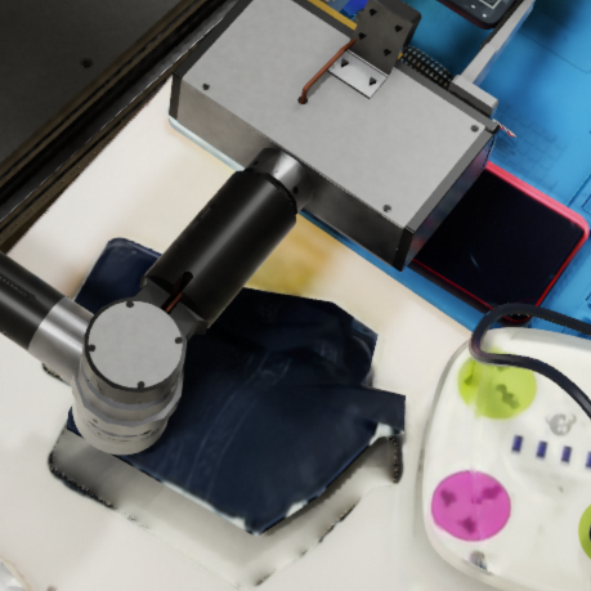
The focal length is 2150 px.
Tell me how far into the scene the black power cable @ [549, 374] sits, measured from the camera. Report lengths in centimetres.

105.6 centimetres.

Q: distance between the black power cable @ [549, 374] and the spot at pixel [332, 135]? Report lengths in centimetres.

16.7 centimetres.

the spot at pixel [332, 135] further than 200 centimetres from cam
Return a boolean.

False

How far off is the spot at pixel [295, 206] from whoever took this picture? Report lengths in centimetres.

110.5 centimetres.

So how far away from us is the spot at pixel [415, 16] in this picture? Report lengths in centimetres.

111.2 centimetres.

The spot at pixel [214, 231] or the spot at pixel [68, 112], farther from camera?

The spot at pixel [68, 112].

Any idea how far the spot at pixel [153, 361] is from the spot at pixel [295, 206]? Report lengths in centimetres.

11.7 centimetres.

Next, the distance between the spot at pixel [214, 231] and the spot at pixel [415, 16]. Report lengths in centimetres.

15.7 centimetres.

